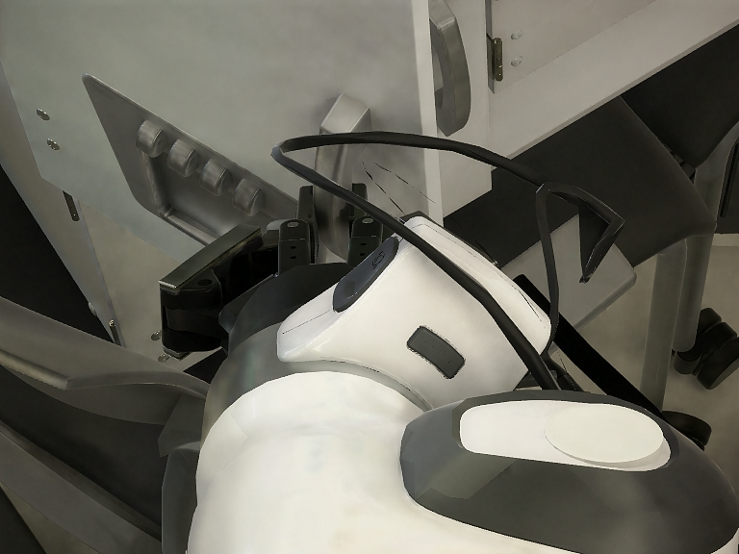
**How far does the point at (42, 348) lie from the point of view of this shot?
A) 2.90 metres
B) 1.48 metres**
B

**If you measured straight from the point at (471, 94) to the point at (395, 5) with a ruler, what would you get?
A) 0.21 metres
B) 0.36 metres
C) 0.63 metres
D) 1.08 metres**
C

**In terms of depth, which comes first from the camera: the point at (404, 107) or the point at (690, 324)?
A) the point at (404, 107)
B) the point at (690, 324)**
A

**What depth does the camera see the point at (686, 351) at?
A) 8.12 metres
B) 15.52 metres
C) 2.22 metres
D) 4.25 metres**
C

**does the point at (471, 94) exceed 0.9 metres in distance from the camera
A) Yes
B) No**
A

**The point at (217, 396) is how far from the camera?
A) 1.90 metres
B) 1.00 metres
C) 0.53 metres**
B

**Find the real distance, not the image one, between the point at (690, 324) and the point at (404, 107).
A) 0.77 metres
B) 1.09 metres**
B

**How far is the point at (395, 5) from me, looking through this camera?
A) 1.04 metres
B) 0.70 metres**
A

